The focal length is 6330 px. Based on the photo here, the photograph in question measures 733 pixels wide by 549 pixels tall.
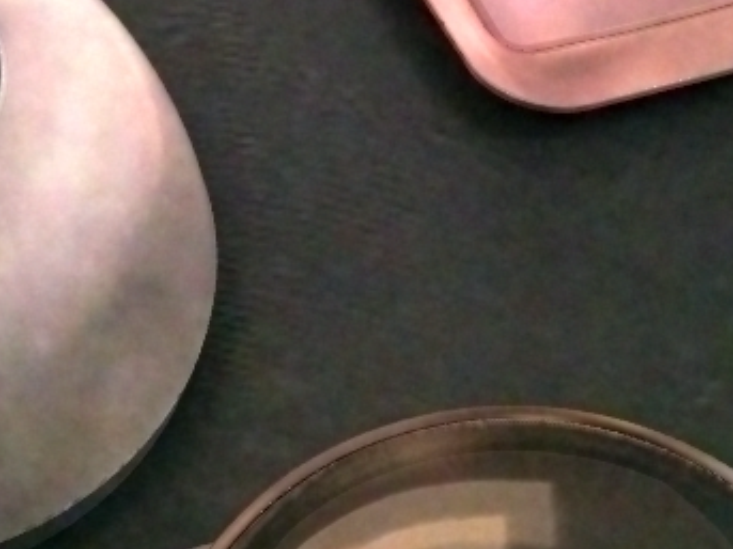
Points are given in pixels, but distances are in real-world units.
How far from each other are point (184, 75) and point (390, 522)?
157mm

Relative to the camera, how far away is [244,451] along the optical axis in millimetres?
1105

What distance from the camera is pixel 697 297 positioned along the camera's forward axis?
44.36 inches

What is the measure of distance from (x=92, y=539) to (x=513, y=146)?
0.370ft

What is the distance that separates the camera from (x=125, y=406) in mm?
1078

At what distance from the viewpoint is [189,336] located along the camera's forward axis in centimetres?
109.2

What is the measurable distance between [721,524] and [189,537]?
0.379ft

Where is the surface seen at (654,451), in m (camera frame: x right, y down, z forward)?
(0.047, 0.029, 1.029)

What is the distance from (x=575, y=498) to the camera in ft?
3.345

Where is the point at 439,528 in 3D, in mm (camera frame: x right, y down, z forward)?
(12, 41, 1015)

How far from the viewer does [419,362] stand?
1117 millimetres

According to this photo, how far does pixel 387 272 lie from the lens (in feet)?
3.697

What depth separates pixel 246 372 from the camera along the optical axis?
3.654 ft

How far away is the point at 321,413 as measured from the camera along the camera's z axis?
1.110m

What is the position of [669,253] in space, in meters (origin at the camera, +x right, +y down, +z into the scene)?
(0.054, -0.004, 1.132)
